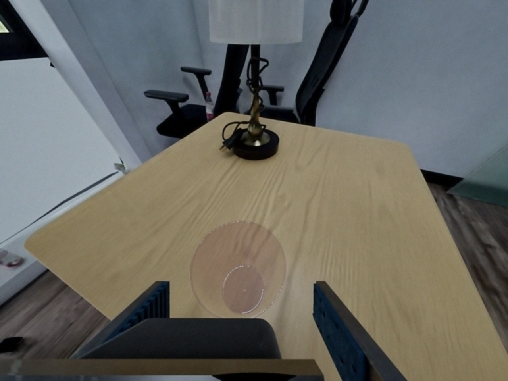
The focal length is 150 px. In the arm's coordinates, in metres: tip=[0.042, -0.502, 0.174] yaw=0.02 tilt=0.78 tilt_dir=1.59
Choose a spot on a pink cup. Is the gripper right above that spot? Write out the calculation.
Pink cup: at (247, 271)
Going straight down, the gripper lands at: (245, 316)
Offset right in the picture ≈ 0.000 m
Offset up in the picture ≈ 0.047 m
Picture right, in the arm's axes = (cos(yaw), sin(yaw)) = (cos(0.02), sin(0.02)) = (1.000, 0.020)
Picture up, in the arm's axes = (-sin(yaw), cos(yaw)) = (-0.020, 1.000)
Move = offset right × picture right + offset up × picture up = 0.000 × (1.000, 0.020) + 0.047 × (-0.020, 1.000) = (-0.001, 0.047) m
Target = tip + move = (0.042, -0.502) + (-0.001, 0.047) = (0.041, -0.455) m
Distance to move = √((-0.001)² + 0.047²) = 0.047 m
Lined up (within 0.02 m)? 0.047 ≥ 0.02, so no
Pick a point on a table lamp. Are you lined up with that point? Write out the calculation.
Table lamp: at (249, 25)
Going straight down, the gripper lands at: (245, 316)
Offset right in the picture ≈ 0.001 m
Offset up in the picture ≈ 0.288 m
Picture right, in the arm's axes = (cos(yaw), sin(yaw)) = (cos(0.02), sin(0.02)) = (1.000, 0.020)
Picture up, in the arm's axes = (-sin(yaw), cos(yaw)) = (-0.020, 1.000)
Move = offset right × picture right + offset up × picture up = 0.001 × (1.000, 0.020) + 0.288 × (-0.020, 1.000) = (-0.005, 0.288) m
Target = tip + move = (0.042, -0.502) + (-0.005, 0.288) = (0.037, -0.214) m
Distance to move = √((-0.005)² + 0.288²) = 0.288 m
Lined up (within 0.02 m)? 0.288 ≥ 0.02, so no
